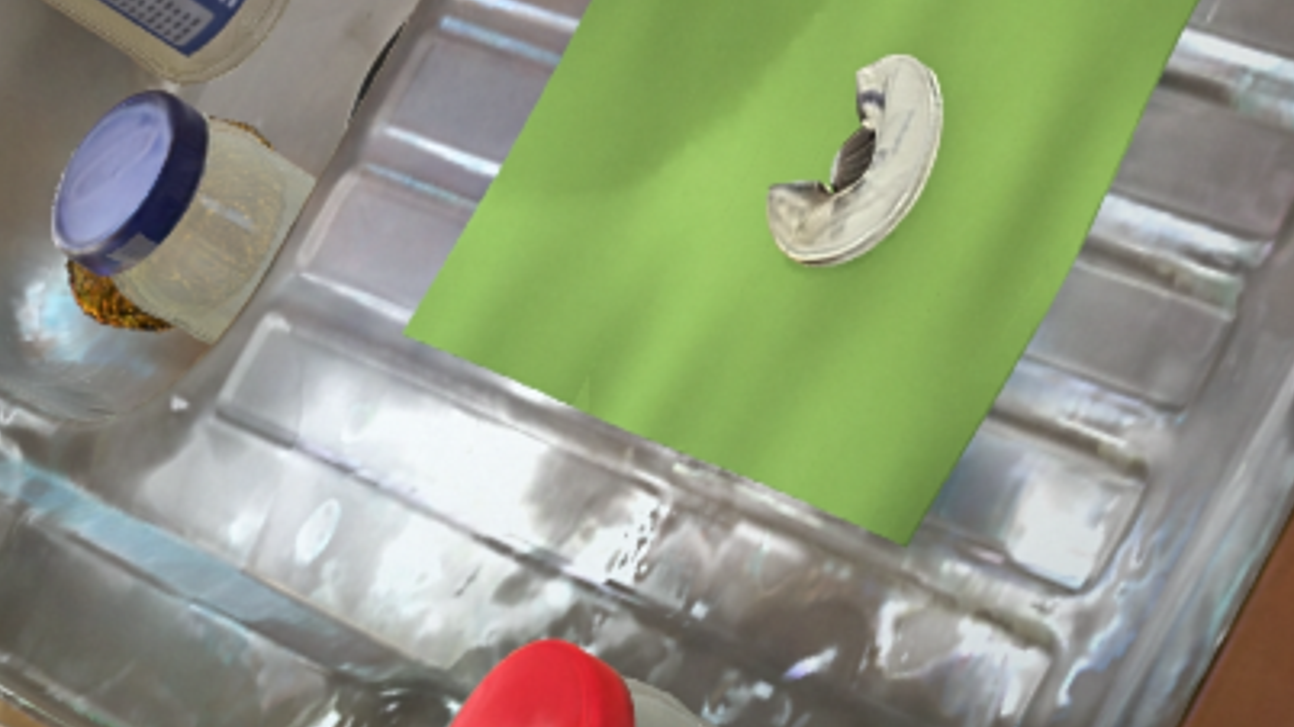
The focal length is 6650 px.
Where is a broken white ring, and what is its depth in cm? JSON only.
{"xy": [902, 123], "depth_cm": 198.2}
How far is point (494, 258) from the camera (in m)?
2.120
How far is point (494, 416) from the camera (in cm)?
209.0
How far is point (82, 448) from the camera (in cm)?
226.4
